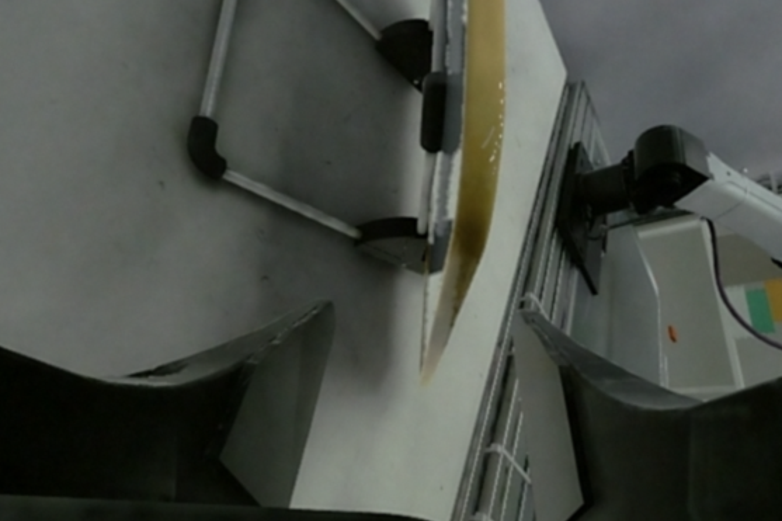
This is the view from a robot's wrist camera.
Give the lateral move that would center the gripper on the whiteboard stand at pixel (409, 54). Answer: 2.0 centimetres to the left
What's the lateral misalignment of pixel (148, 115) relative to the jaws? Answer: 10.9 centimetres to the left
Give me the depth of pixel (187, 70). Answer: approx. 19.6 centimetres
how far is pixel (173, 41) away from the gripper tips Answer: approx. 15.6 centimetres
